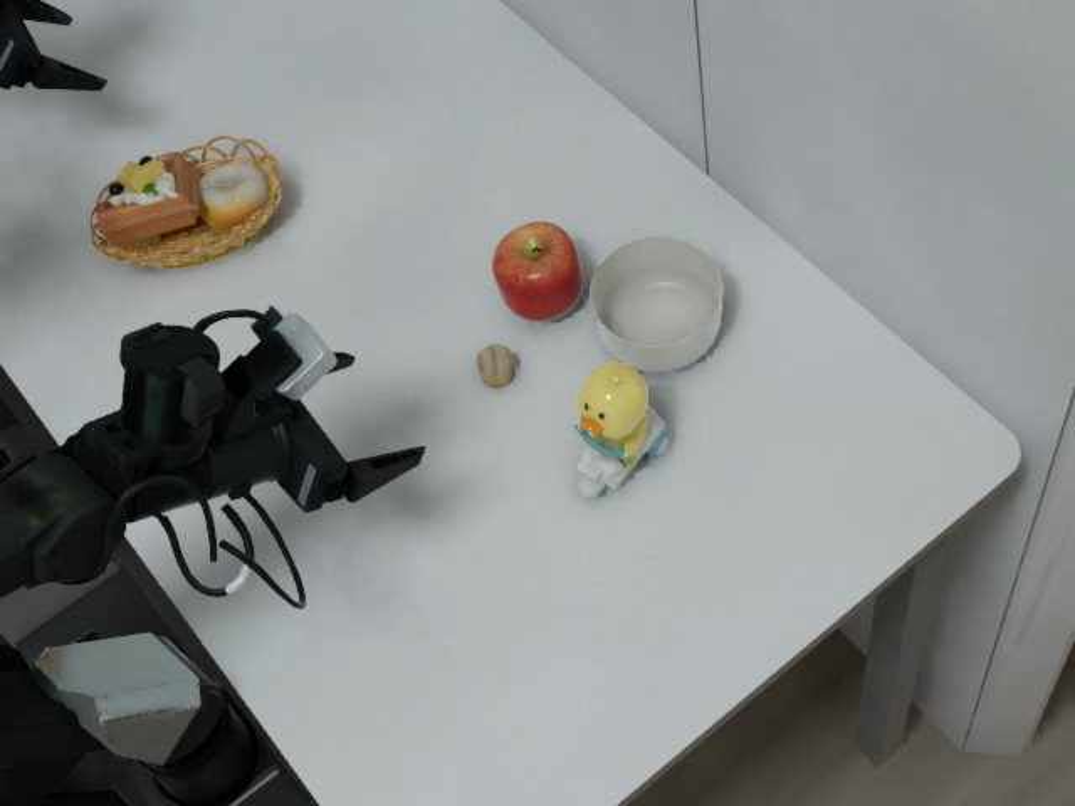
Input: Width across the brown toy dessert, please. Measure in feet. Tell me briefly.
Output: About 0.3 feet across.
Input: I'm curious how wide the bowl is. Measure in feet. Tell me briefly.
Output: Probably around 0.4 feet.
